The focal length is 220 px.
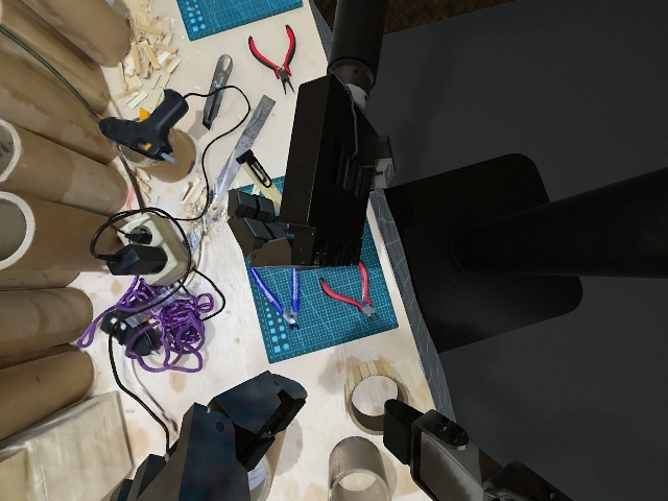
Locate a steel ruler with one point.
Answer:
[234, 165]

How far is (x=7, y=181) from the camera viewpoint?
257 mm

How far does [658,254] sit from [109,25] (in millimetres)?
883

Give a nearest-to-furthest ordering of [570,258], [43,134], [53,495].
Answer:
[53,495] → [43,134] → [570,258]

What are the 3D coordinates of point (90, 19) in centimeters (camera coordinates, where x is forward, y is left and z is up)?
(34.6, 38.6, 36.6)

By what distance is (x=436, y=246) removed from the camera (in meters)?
0.731

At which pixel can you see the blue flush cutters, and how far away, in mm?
(294,310), 361 mm

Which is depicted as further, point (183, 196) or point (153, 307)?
point (183, 196)

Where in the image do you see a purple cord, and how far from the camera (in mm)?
(170, 324), 331 mm

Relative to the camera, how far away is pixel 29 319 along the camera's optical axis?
28.8 cm

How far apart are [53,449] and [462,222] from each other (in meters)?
0.971

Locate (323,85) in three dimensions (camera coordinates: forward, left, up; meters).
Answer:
(0.172, 0.009, 0.130)

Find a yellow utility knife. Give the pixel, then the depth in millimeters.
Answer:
[258,175], 275 millimeters

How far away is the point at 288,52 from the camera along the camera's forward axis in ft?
1.305

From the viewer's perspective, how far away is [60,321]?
1.052ft

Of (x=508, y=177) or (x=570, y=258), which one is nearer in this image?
(x=570, y=258)

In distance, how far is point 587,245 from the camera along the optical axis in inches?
13.75

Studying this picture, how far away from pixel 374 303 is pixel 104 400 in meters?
0.446

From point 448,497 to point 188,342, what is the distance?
36.5 centimetres

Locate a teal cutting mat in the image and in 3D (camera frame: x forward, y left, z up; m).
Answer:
[330, 315], at (0.367, 0.006, -0.109)

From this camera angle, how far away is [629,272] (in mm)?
327

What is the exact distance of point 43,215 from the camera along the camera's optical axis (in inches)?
10.08
